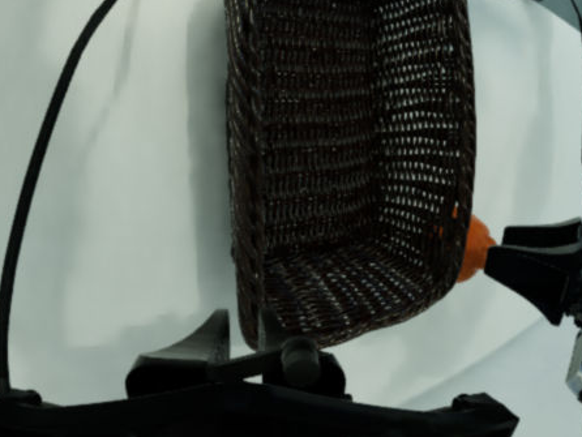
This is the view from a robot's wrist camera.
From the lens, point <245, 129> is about 17.9 cm away.
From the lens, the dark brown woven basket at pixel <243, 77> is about 17.7 cm away.
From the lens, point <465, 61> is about 24.2 cm away.
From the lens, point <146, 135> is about 25.1 cm away.
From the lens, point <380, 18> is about 29.0 cm away.
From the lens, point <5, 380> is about 8.5 cm away.
